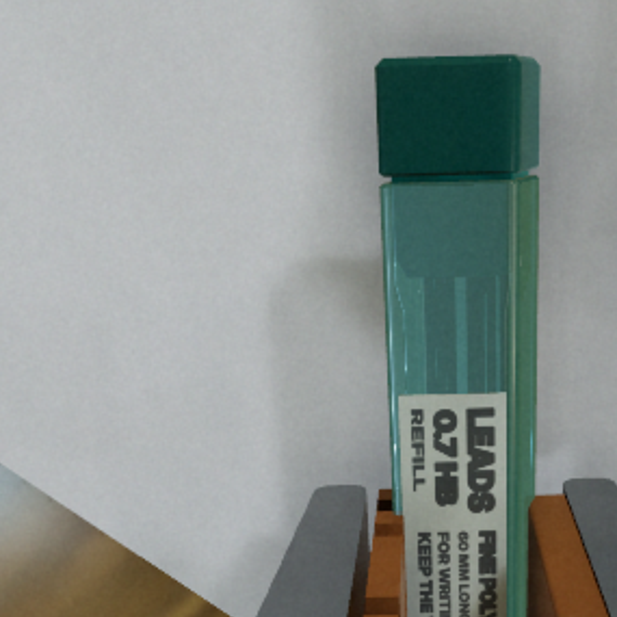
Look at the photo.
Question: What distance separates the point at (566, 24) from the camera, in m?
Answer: 0.083m

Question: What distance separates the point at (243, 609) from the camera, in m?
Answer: 0.099m

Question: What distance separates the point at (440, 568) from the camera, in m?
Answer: 0.063m

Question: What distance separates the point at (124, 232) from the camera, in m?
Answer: 0.092m

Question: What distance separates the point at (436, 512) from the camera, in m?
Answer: 0.062m

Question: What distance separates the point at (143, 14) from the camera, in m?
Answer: 0.087m

